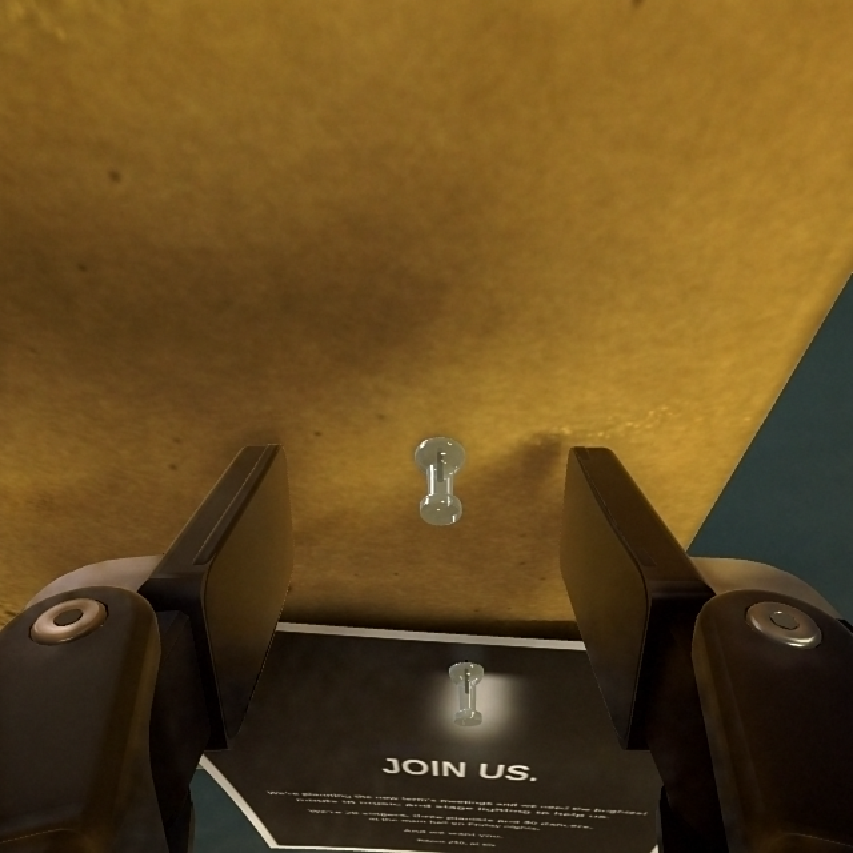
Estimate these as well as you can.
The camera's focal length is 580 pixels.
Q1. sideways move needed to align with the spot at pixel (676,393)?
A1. Right: 1.6 inches

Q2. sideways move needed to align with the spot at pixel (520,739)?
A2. Right: 1.3 inches

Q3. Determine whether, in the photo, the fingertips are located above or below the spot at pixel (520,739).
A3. Above

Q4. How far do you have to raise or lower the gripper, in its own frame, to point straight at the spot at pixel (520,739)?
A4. Down: 5.1 inches

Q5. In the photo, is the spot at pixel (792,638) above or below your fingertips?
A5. Below

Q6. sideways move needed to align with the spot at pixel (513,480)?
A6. Right: 0.6 inches

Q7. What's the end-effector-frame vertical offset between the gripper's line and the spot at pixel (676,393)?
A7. Up: 0.6 inches

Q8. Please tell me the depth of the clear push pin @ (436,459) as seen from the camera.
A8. 3.9 inches

